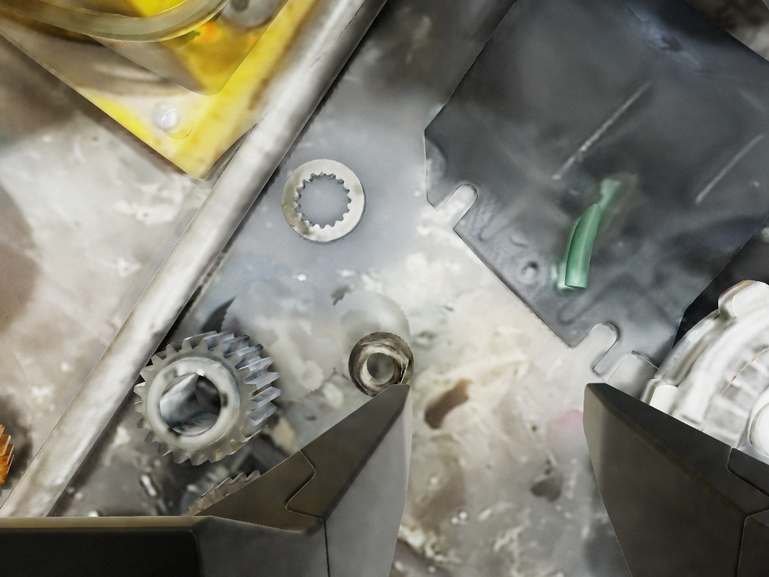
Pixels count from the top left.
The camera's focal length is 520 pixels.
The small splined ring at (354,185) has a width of 0.028m.
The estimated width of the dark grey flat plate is 0.106m.
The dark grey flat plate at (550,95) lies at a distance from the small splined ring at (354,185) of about 0.071m.
